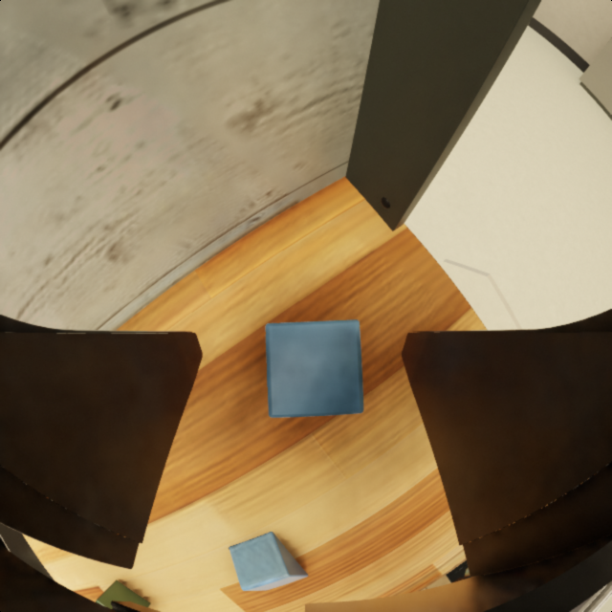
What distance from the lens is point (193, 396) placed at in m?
0.143

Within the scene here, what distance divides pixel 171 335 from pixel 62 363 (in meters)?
0.042

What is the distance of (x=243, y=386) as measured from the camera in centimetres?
14.4

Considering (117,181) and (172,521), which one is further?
(172,521)

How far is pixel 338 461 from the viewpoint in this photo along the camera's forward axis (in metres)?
0.137

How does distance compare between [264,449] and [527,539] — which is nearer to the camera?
[527,539]

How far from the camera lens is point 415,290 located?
0.502 feet

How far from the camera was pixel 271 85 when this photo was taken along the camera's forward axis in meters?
0.076

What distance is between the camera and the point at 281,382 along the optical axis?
8.7 cm

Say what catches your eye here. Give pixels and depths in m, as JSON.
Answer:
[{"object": "blue block", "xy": [324, 361], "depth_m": 0.088}]

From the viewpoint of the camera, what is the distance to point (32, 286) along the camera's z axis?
76mm

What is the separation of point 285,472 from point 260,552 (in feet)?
0.165

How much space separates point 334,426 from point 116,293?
0.124m

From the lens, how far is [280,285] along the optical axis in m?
0.154

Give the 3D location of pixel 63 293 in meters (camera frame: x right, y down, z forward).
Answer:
(-0.098, -0.005, 0.093)

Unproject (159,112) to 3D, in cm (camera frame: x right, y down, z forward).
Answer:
(-4.0, -5.2, 6.2)

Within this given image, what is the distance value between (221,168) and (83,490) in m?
0.107

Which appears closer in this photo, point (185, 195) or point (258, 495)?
point (185, 195)
